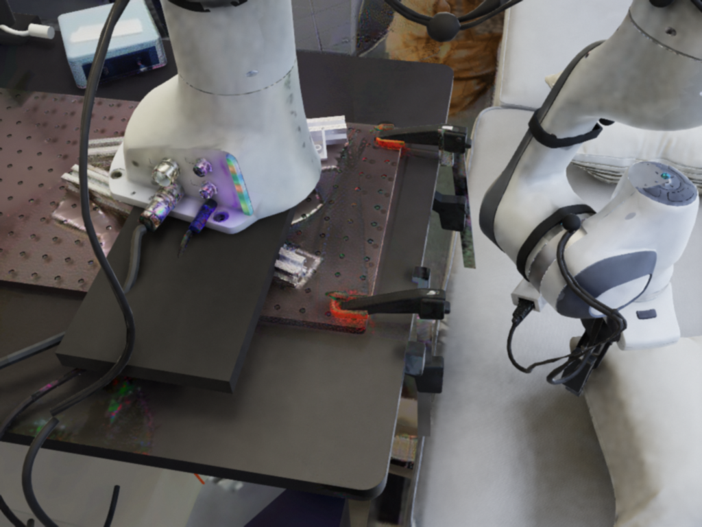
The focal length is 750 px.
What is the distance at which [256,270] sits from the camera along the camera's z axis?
0.713 metres

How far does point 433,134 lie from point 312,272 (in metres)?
0.222

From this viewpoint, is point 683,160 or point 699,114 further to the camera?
point 683,160

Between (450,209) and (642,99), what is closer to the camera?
(642,99)

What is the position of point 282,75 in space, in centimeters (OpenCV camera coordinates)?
(-6.1, -16.9, 67.3)

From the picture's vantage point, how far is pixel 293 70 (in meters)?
0.690

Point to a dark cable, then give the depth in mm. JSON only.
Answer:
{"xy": [12, 357], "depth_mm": 679}

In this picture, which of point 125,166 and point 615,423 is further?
point 615,423

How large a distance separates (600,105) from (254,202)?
1.088ft

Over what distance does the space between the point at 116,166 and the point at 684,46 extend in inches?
21.87

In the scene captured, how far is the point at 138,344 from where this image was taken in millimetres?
662

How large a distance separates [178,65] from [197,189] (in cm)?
13.2

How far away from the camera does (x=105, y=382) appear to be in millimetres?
645

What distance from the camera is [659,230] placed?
72.7 cm

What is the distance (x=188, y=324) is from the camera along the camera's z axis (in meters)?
0.674

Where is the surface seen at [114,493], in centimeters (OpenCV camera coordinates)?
(-32.7, 31.9, 104.2)

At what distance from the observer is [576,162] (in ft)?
4.018

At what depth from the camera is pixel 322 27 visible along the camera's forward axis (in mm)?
2140
